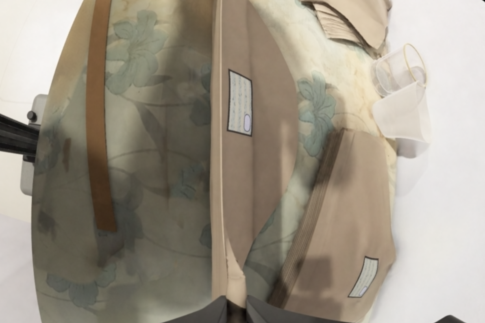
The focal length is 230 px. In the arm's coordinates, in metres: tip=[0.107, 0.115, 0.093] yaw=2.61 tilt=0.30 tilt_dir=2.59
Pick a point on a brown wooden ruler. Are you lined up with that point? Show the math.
Brown wooden ruler: pixel (100, 200)
Where the gripper would land: (185, 224)
Error right in the image ≈ -0.103 m
Error up in the image ≈ 0.027 m
Image right, in the arm's axes = (cos(yaw), sin(yaw)) = (cos(2.61), sin(2.61)) = (-0.862, 0.507)
Image up, in the arm's axes = (-sin(yaw), cos(yaw)) = (-0.507, -0.862)
Move = error right × image right + error up × image up = -0.103 × (-0.862, 0.507) + 0.027 × (-0.507, -0.862) = (0.075, -0.075) m
Target = tip + move = (0.107, 0.115) + (0.075, -0.075) = (0.182, 0.040) m
Distance to move = √(0.075² + (-0.075)²) = 0.106 m
Lined up (within 0.02 m)? 0.106 ≥ 0.02, so no
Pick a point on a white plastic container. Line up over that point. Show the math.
White plastic container: pixel (387, 112)
Where the gripper would land: (185, 224)
Error right in the image ≈ 0.342 m
Error up in the image ≈ 0.162 m
Image right, in the arm's axes = (cos(yaw), sin(yaw)) = (cos(2.61), sin(2.61)) = (-0.862, 0.507)
Image up, in the arm's axes = (-sin(yaw), cos(yaw)) = (-0.507, -0.862)
Move = error right × image right + error up × image up = 0.342 × (-0.862, 0.507) + 0.162 × (-0.507, -0.862) = (-0.377, 0.034) m
Target = tip + move = (0.107, 0.115) + (-0.377, 0.034) = (-0.270, 0.149) m
Distance to move = √((-0.377)² + 0.034²) = 0.379 m
Lined up before the move (within 0.02 m)? 0.379 ≥ 0.02, so no
